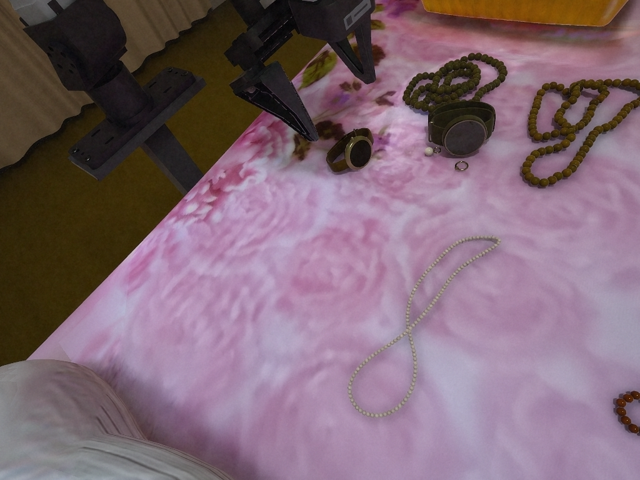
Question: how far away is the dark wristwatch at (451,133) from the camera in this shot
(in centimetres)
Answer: 33.5

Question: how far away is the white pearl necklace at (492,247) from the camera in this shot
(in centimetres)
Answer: 28.9

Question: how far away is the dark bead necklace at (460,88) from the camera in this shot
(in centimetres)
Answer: 39.2

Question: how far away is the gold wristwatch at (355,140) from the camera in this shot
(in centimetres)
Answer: 35.8

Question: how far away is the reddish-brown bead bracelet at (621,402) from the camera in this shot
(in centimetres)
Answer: 21.6

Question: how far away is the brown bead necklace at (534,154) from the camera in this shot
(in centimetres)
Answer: 32.4

